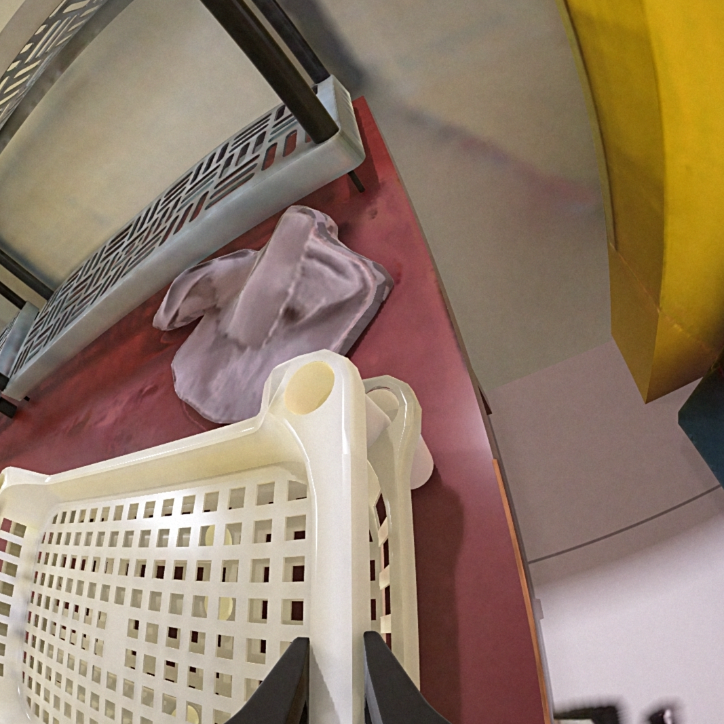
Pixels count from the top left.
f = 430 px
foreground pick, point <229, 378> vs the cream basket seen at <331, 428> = cream basket seen at <331, 428>
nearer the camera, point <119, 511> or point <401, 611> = point <401, 611>
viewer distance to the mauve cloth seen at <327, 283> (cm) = 24.1
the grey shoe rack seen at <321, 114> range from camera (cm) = 25.5
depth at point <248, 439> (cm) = 15.5
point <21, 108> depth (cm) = 33.8
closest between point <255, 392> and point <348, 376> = point <348, 376>
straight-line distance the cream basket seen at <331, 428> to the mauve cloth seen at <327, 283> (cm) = 14.9
